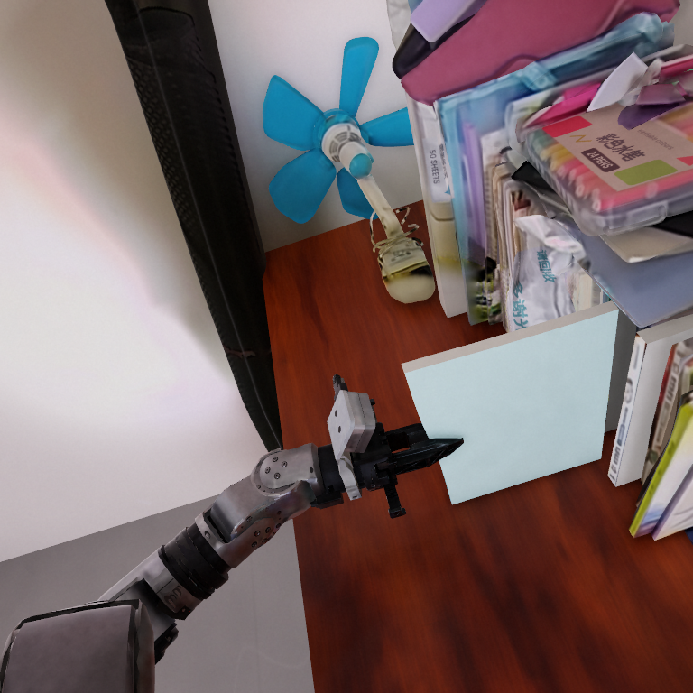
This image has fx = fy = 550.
Looking at this photo, what's the depth of the file case at (485, 116), in mm? Leave out the unit. Answer: 563
The file case at (485, 116) to pixel (161, 608), how far, in mm? Leave out the unit. Answer: 564
I'm trying to figure out if pixel (584, 63) or pixel (490, 301) is closer to the camera. Which? Answer: pixel (584, 63)
Give me the depth of pixel (533, 283). (Unit: mm) Leave out the unit. Answer: 536
